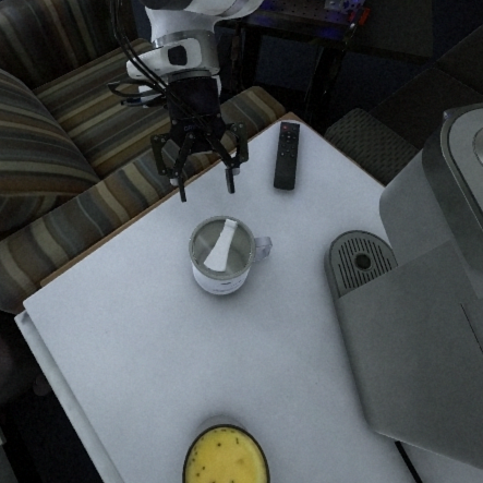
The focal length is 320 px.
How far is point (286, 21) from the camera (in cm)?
73.7
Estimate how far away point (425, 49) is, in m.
0.694
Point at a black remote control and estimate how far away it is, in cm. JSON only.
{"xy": [288, 147], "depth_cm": 61.5}
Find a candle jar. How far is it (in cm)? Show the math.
Location: (209, 480)
Endpoints: (183, 467), (267, 467)
Size in the image = 267 − 183 = 84 px
Real size ≈ 8.6 cm
Depth = focal length × real size ÷ size in the image = 320 × 8.6 ÷ 84 = 32.8 cm
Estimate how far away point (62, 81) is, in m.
1.062
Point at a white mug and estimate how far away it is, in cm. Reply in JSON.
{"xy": [229, 287], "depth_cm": 45.9}
